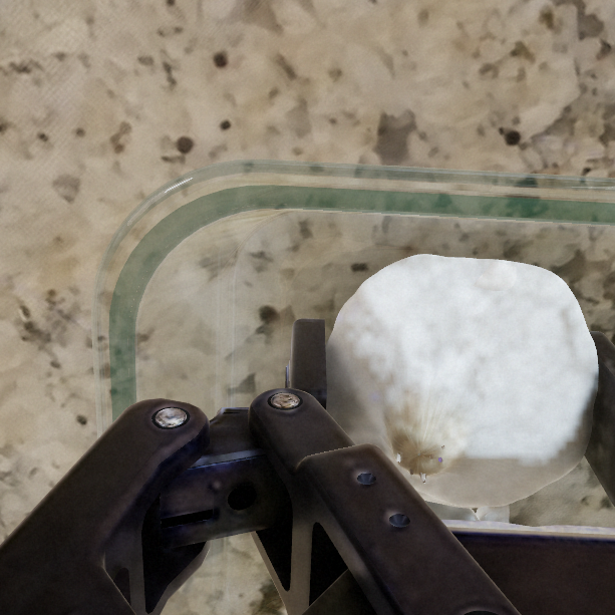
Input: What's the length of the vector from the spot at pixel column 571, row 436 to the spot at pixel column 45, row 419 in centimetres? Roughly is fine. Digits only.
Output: 14
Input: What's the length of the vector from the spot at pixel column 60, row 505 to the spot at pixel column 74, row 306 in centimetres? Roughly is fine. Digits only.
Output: 10
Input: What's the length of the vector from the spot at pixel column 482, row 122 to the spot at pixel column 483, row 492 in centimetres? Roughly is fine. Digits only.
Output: 9
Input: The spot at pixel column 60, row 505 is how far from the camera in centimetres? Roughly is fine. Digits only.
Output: 9
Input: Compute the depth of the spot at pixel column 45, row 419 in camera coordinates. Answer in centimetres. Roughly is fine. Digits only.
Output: 20
